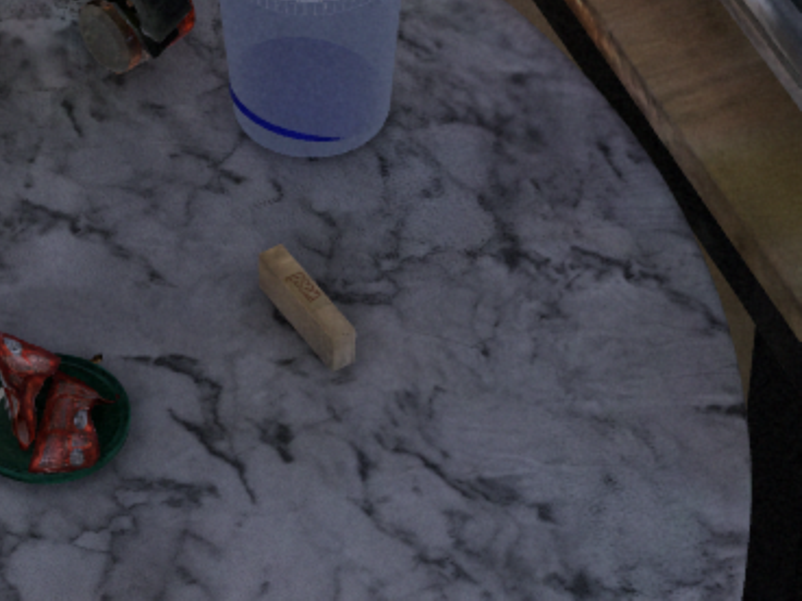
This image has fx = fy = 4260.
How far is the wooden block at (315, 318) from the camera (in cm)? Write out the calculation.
True span ≈ 7.9 cm
Opposite edges: (260, 252), (352, 361)
Span in the image = sqrt((352 - 260)^2 + (361 - 252)^2) = 143 px
Distance from the camera = focal length * true span / span in the image = 4260 * 7.9 / 143 = 235.3 cm
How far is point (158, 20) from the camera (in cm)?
229.8
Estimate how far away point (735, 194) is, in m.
2.252
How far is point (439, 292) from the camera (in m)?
2.279
